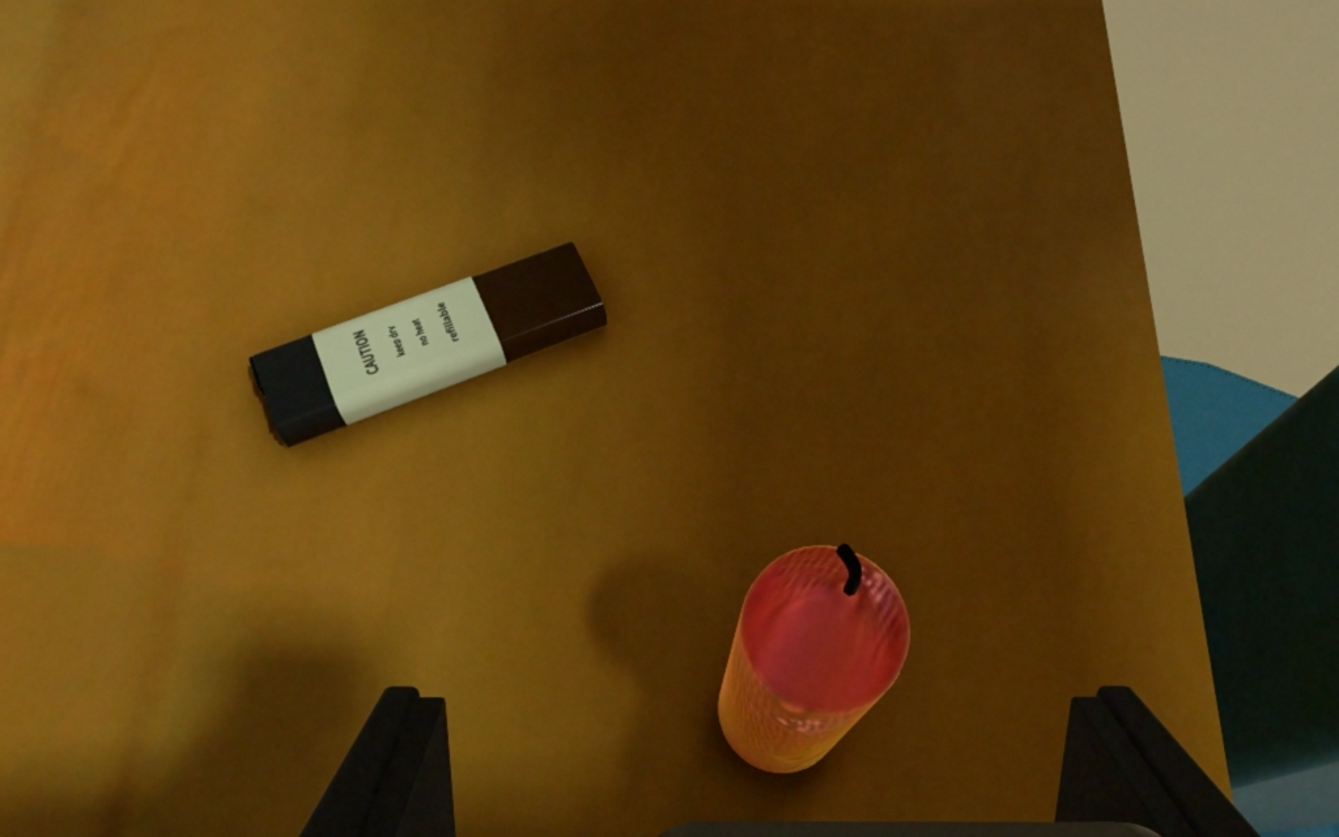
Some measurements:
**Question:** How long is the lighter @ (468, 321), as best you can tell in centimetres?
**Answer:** about 8.2 centimetres

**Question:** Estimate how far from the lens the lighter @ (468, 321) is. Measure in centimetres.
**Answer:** about 25.5 centimetres

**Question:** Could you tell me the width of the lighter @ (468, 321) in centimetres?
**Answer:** about 2.4 centimetres

